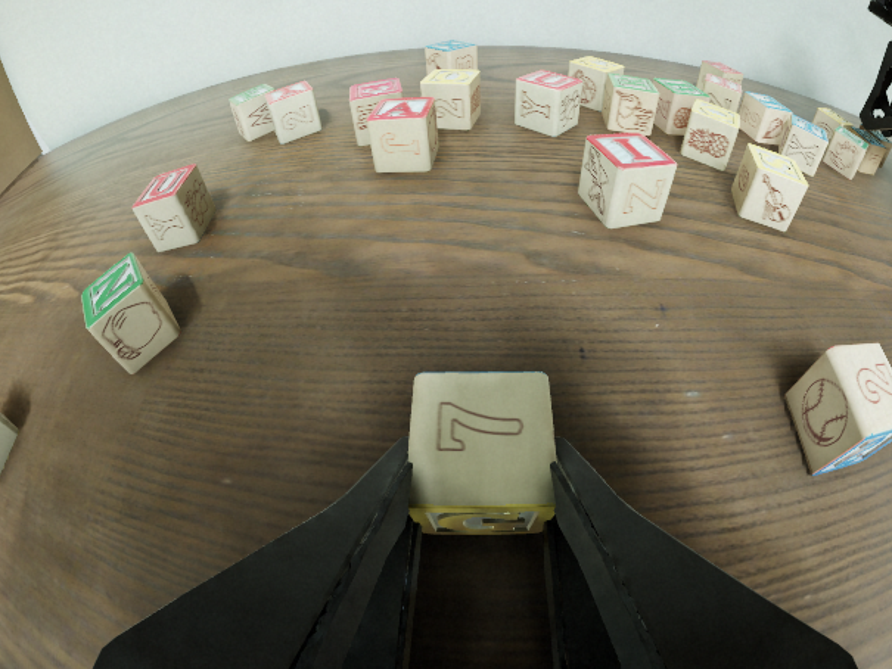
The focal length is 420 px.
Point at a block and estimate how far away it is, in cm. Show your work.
Location: (506, 423)
Opposite edges: (408, 453), (555, 453)
Apparent span = 555 - 408 = 147 px
Physical span ≈ 2.9 cm
Distance = focal length · physical span / apparent span = 420 · 2.9 / 147 = 8.3 cm
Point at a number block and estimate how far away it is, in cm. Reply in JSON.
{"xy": [832, 401], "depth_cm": 9.2}
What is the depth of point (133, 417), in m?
0.116
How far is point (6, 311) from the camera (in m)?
0.154
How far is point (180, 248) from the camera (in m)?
0.173
